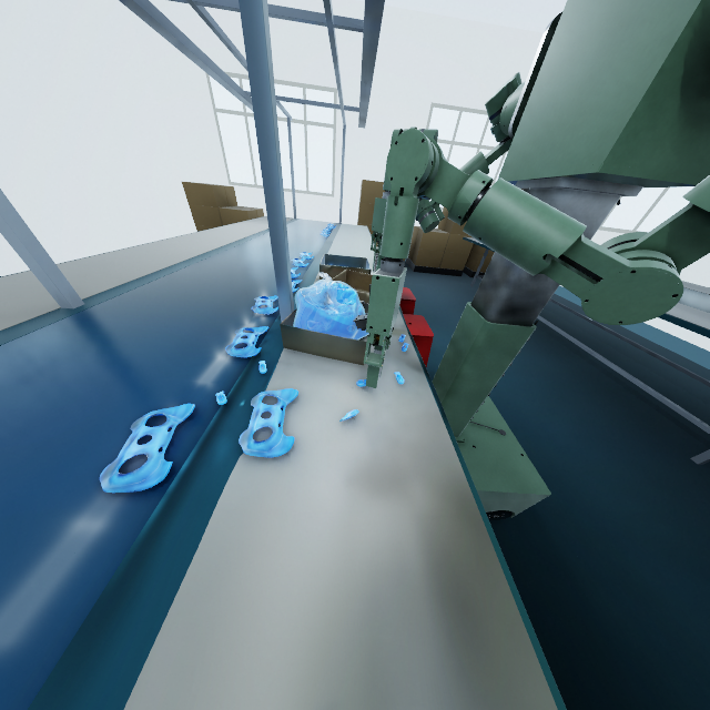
Question: How far does the blue controller shell located at 108,480 lie from the point of view of this shot?
Answer: approx. 29.3 cm

Question: How far does the spot at 369,68 lie from the point of view of this shot?
Answer: approx. 126.5 cm

Question: How far does the spot at 497,600 lie from the point of view of this shot?
Answer: approx. 24.7 cm

